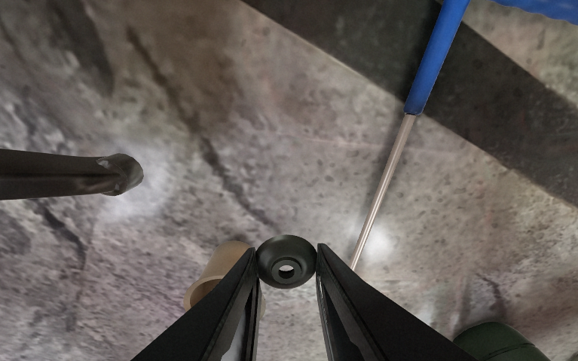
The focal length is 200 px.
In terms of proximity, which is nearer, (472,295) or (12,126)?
(12,126)

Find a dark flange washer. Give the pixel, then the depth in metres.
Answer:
(303, 252), 0.091 metres

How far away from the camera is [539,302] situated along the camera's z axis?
22.6cm

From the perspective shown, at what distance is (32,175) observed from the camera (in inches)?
3.66

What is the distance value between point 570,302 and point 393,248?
241 mm

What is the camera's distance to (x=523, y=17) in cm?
12.4

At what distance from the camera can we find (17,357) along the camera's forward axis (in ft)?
0.760

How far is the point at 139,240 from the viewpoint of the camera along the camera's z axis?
6.94 inches

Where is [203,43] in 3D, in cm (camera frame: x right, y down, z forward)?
(-5.4, -8.7, 12.4)

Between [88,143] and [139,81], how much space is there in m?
0.063

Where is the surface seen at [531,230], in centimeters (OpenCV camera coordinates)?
(23.2, 4.7, 18.7)

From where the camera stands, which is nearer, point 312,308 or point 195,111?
point 195,111

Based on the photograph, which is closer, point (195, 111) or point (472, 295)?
point (195, 111)

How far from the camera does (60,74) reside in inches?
5.01

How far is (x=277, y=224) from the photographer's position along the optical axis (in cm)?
17.5

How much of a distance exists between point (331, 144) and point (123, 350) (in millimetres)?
336

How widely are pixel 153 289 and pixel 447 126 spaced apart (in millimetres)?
304

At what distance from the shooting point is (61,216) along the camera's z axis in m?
0.165
